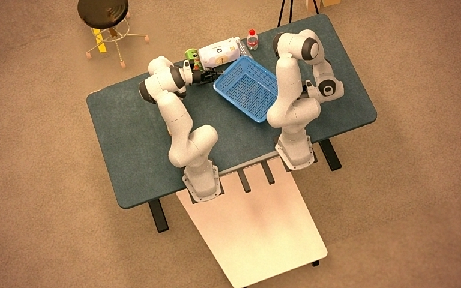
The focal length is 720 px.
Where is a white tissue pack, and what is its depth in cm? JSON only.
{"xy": [222, 52], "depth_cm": 383.6}
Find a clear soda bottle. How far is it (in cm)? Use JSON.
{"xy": [251, 44], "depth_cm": 389.8}
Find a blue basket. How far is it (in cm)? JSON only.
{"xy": [245, 60], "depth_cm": 383.3}
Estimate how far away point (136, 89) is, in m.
3.893
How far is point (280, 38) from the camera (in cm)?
324.4
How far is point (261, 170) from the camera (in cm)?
425.5
